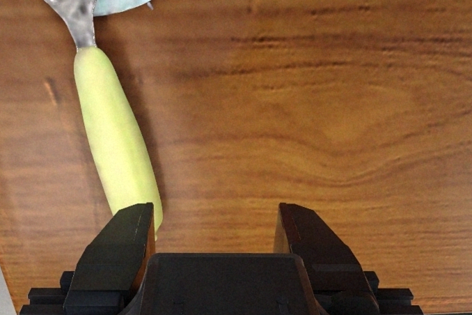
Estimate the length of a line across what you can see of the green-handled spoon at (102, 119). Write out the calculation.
True size ≈ 2.0 cm
Edges: (84, 125), (132, 111)
Size in pixels = √((132 − 84)² + (125 − 111)²) = 50 px
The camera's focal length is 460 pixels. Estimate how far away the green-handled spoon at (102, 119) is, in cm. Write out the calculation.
Depth = focal length × true size ÷ size in pixels = 460 × 2.0 ÷ 50 = 18.4 cm
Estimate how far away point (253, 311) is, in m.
0.070
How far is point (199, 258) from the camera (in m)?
0.081
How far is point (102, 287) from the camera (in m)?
0.110
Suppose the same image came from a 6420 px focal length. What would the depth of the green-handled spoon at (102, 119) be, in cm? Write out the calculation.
Depth = focal length × true size ÷ size in pixels = 6420 × 2.0 ÷ 50 = 256.8 cm
